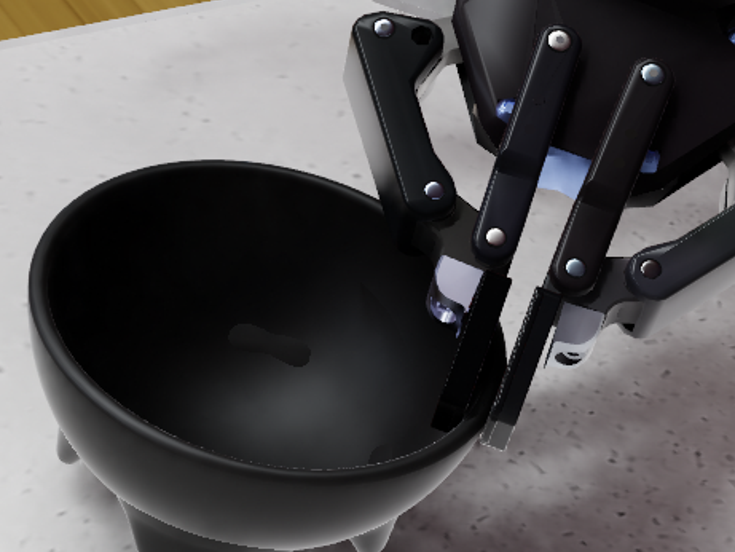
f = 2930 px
Give me the depth of the point at 310,130. I need it in cm. Use a full sentence.

The z-distance from the camera to the point at 310,130 is 92.3 centimeters.

which is deeper the point at 23,305 or the point at 212,528
Use a full sentence.

Measured from the camera, the farther of the point at 23,305 and the point at 212,528 is the point at 23,305.

What distance separates the point at 70,522 from the camera, in cm? Answer in a sentence.

The camera's distance to the point at 70,522 comes out to 76.9 centimeters.

In this picture, how far from the camera is the point at 346,359, in cm? Use a full sentence.

The point at 346,359 lies at roughly 78.8 centimeters from the camera.

how far between the point at 23,305 and the point at 310,130
I need it in cm. Use a full sentence.

The 3D distance between the point at 23,305 and the point at 310,130 comes to 13.4 centimeters.

